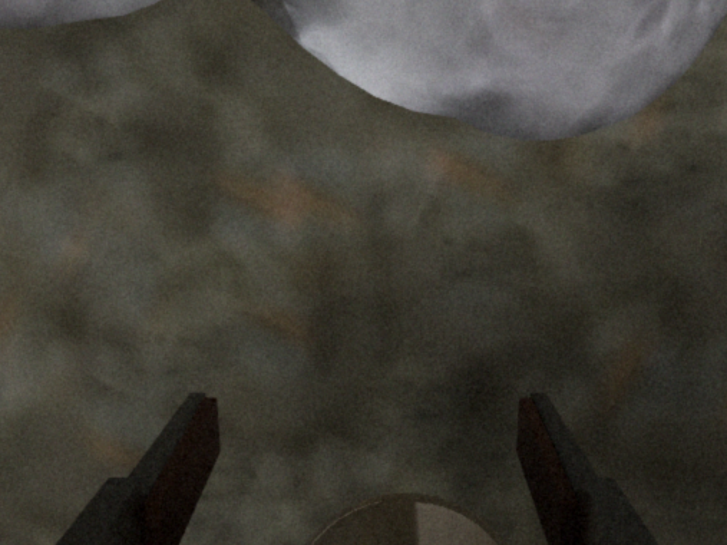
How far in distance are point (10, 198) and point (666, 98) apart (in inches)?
9.48

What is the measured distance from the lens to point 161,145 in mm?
266

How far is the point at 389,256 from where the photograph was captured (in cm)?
26.8

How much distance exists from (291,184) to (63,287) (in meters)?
0.093

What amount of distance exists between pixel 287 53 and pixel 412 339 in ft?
0.371

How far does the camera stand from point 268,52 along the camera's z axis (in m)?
0.261

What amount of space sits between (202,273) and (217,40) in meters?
0.084

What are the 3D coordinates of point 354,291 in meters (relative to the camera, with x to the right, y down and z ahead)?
(-0.003, 0.007, 0.270)

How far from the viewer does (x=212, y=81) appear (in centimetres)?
26.3

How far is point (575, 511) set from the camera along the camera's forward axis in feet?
0.436

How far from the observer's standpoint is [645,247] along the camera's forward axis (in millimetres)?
264

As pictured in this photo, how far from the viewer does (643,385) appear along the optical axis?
0.270 metres

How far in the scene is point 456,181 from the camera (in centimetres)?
26.4

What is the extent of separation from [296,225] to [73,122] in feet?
0.289

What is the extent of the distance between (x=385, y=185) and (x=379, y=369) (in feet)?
0.224

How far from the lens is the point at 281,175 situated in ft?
0.872

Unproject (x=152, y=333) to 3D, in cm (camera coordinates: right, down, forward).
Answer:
(-7.8, 2.3, 27.4)

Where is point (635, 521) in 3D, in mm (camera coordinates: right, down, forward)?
(45, 41, 118)
